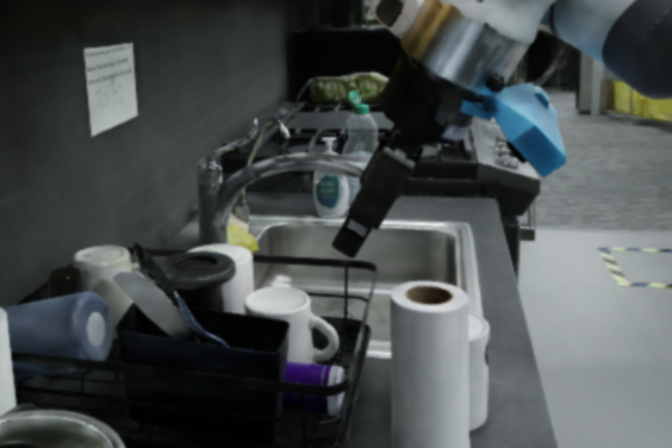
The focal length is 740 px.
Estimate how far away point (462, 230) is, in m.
1.391
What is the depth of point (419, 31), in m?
0.557
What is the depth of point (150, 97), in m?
1.311
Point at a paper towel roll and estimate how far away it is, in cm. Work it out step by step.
Position in the image: (436, 389)
Opposite edges: (392, 394), (468, 393)
Size in pixels = sqrt((468 - 392)^2 + (394 - 393)^2) = 76 px
Real size ≈ 6.5 cm
Depth = focal length * real size / size in pixels = 740 * 6.5 / 76 = 63.3 cm
